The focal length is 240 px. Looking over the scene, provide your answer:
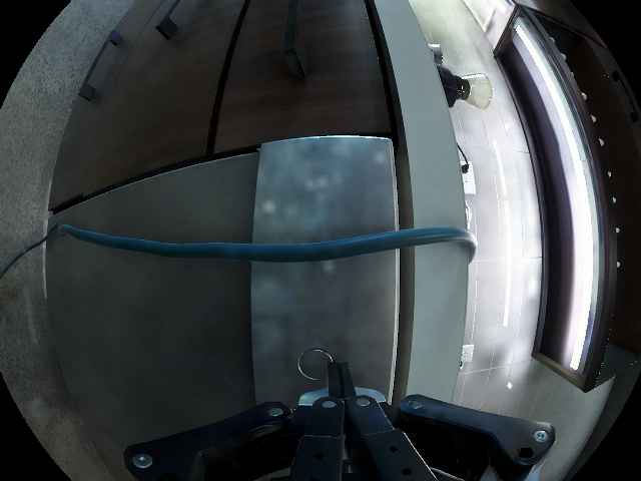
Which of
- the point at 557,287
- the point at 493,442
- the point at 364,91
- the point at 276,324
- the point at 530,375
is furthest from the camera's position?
the point at 530,375

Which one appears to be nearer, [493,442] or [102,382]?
[493,442]

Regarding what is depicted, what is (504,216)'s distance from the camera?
2.146 ft

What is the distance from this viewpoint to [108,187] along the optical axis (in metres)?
0.230

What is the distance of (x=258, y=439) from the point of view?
0.065 meters

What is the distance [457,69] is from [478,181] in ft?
1.688

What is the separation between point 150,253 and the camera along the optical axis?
0.119 meters

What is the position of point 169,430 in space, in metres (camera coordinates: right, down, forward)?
(-0.164, 0.206, 0.163)

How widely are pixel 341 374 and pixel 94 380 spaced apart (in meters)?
0.416

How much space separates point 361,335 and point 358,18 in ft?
0.968

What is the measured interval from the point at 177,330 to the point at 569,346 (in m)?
0.999

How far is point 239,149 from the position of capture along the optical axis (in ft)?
0.606

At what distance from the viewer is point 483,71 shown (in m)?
0.675

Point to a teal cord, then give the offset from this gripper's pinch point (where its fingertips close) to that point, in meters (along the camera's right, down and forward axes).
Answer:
[389,239], offset (0.021, -0.074, -0.015)

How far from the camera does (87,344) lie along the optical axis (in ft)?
0.686

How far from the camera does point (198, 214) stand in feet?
0.545

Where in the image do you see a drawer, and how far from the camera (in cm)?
(63, 181), 28.7 cm

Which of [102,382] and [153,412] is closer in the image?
[153,412]

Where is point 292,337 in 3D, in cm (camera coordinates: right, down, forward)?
(-1.7, 5.9, 13.6)
